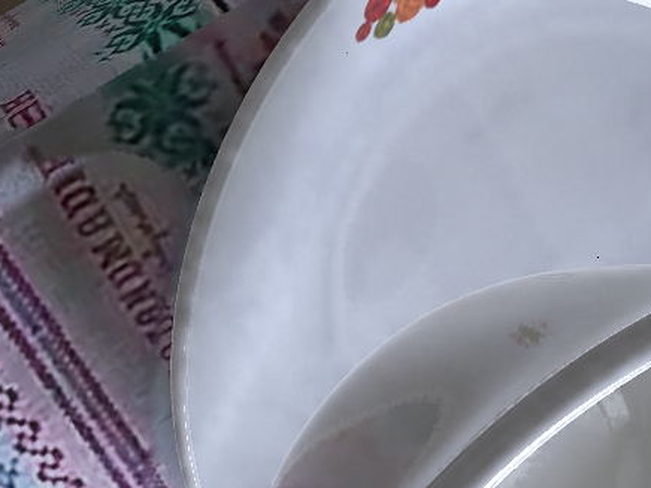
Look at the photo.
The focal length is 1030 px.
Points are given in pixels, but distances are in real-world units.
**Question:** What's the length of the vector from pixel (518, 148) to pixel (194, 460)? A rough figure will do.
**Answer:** 9 centimetres

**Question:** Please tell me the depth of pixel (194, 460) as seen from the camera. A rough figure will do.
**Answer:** 16 centimetres

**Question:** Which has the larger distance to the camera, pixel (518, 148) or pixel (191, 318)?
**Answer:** pixel (518, 148)

